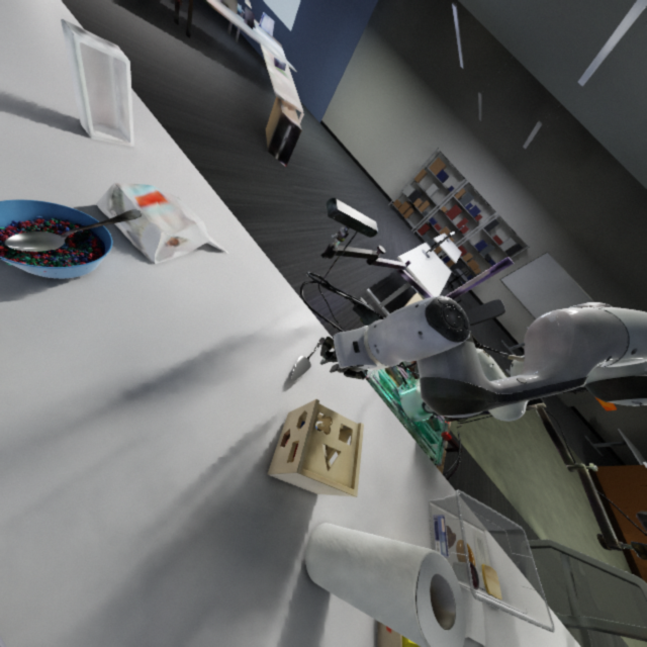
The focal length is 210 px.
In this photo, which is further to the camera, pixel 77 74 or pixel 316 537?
pixel 77 74

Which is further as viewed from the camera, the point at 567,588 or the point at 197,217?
the point at 567,588

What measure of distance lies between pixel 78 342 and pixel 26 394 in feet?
0.336

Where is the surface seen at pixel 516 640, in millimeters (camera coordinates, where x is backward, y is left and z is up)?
(-592, -541, -890)

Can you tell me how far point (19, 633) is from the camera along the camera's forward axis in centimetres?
24.9

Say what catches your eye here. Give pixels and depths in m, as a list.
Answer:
- white paper towel roll (408,596): 0.253 m
- white upright container (106,79): 0.619 m
- spoon (45,242): 0.417 m
- clear plastic bin (509,563): 0.651 m
- shape sorter box (337,428): 0.471 m
- white bag (160,227): 0.551 m

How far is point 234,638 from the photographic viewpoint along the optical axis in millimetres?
331

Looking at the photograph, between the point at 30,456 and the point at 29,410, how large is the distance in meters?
0.069

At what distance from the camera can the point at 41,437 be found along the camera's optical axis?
32.7 cm

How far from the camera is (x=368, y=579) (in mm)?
305

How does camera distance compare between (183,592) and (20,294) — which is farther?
(20,294)

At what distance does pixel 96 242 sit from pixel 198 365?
1.172 feet

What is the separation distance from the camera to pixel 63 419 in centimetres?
34.7

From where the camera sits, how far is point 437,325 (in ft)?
0.912

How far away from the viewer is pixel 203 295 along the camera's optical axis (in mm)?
598

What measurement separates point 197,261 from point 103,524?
593 millimetres

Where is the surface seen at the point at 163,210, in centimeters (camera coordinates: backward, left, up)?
(-56.6, 43.0, 30.2)

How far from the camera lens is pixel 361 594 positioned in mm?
308
